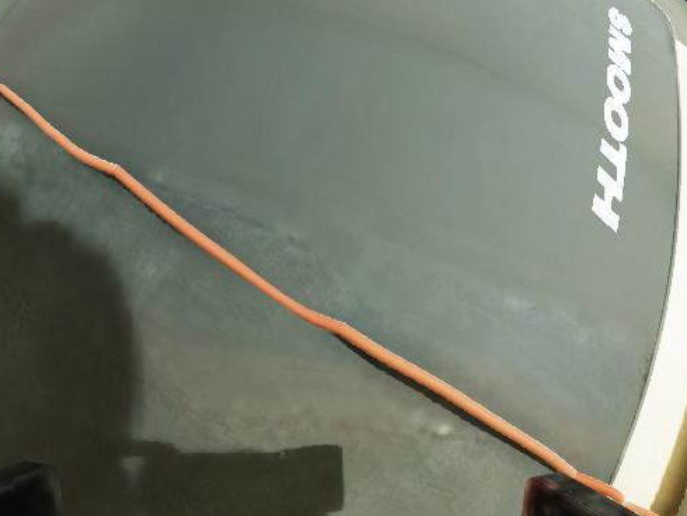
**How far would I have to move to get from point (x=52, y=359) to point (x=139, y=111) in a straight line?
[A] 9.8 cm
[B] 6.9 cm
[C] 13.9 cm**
A

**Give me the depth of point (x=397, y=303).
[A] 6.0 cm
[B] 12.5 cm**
B

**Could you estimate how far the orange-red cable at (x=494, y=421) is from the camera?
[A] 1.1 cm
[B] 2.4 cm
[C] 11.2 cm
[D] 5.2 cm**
C

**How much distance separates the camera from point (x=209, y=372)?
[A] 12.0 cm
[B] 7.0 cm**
A

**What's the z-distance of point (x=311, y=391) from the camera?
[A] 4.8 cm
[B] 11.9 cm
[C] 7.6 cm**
B

